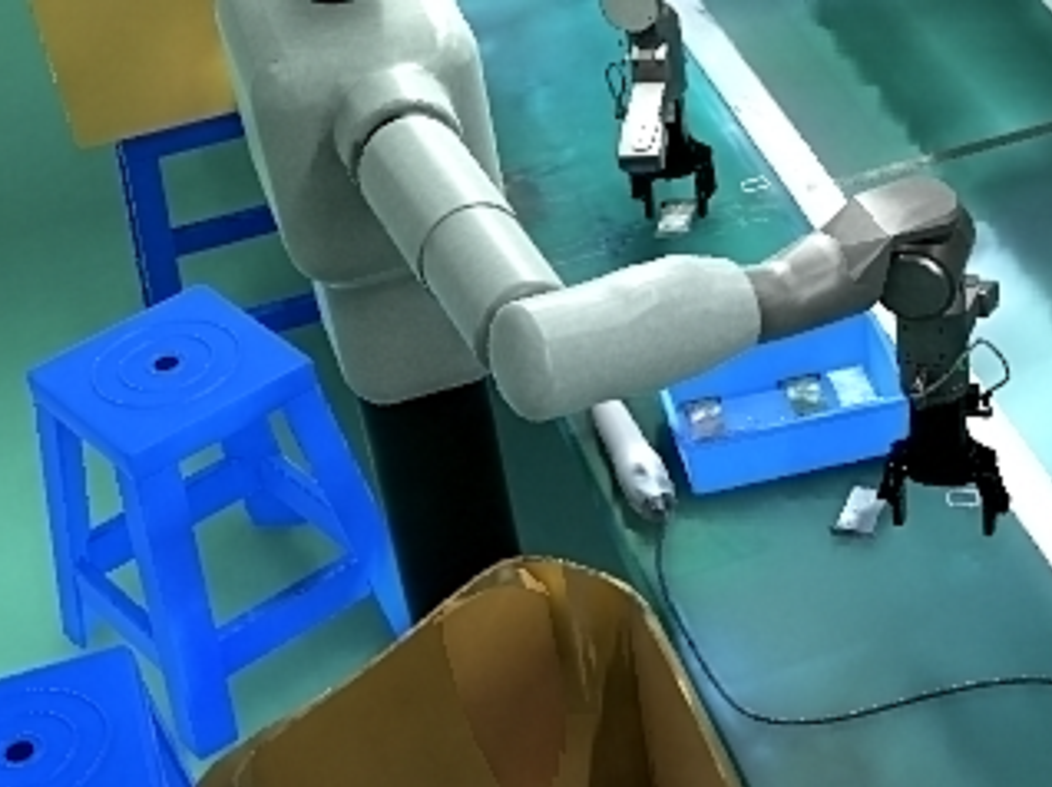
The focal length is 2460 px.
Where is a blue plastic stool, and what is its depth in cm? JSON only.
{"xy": [176, 362], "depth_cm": 314.7}
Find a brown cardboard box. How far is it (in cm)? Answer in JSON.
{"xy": [471, 702], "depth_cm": 230.4}
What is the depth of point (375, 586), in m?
3.321
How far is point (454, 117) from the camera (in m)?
2.027
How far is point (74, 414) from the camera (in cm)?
309.6
